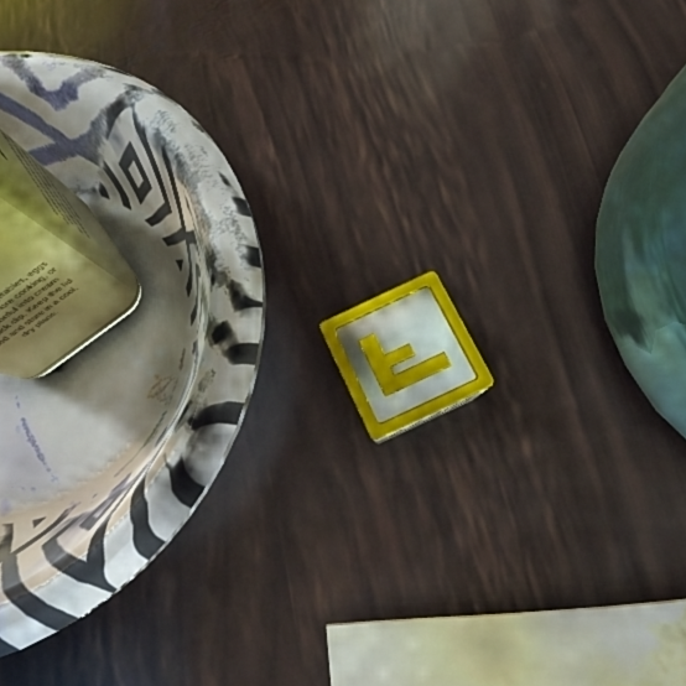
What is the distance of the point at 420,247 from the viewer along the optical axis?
6.42 inches

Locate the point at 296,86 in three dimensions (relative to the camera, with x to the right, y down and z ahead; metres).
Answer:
(-0.015, -0.083, 0.178)

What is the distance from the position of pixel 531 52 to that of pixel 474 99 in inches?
0.92

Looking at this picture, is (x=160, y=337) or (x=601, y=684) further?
(x=160, y=337)

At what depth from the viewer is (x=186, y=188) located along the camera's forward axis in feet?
0.435

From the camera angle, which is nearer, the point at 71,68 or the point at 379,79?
the point at 71,68

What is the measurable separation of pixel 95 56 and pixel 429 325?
15.3 cm

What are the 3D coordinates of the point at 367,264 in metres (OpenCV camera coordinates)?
(0.007, -0.023, 0.163)

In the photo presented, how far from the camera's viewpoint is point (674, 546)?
0.141m

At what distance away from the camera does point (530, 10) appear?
17.6cm

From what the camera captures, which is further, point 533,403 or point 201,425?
point 533,403

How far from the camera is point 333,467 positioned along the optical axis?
0.501 ft

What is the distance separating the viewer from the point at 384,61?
0.177 m

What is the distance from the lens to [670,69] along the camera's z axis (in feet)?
0.548

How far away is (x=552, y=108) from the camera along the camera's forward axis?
0.168 m

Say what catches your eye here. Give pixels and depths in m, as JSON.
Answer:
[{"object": "small alphabet block", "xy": [370, 343], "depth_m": 0.126}]

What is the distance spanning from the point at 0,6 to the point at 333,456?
0.199 meters

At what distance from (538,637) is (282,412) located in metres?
0.081
